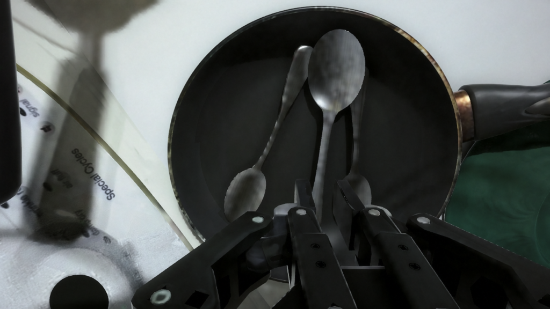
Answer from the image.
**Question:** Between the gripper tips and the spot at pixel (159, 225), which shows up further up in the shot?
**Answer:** the gripper tips

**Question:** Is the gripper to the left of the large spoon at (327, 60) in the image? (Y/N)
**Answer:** Y

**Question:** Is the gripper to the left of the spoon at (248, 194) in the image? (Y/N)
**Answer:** N

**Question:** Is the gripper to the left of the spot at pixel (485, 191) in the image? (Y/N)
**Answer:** Y

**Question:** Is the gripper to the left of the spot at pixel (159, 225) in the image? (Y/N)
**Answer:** N

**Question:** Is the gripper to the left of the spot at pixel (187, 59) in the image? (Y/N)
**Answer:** N

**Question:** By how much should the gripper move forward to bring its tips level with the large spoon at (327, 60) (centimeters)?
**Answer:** ~6.1cm

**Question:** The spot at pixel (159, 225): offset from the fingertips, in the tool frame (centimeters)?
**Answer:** 11.5cm left, 5.1cm down, 4.8cm forward

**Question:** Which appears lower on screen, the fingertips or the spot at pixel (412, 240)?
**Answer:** the spot at pixel (412, 240)

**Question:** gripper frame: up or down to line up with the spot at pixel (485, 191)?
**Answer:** down

